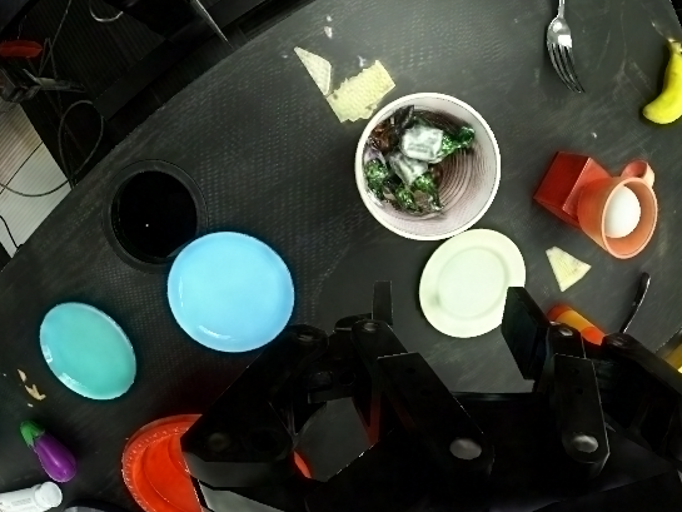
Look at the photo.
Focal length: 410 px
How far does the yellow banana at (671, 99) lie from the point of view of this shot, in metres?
approximately 0.277 metres
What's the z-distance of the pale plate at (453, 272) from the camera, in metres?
approximately 0.330 metres
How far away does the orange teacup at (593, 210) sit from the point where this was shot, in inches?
approximately 9.7 inches
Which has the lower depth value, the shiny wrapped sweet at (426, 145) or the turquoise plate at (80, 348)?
the shiny wrapped sweet
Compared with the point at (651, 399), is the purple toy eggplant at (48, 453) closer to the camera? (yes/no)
no
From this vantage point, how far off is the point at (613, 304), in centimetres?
approximately 36.5 centimetres
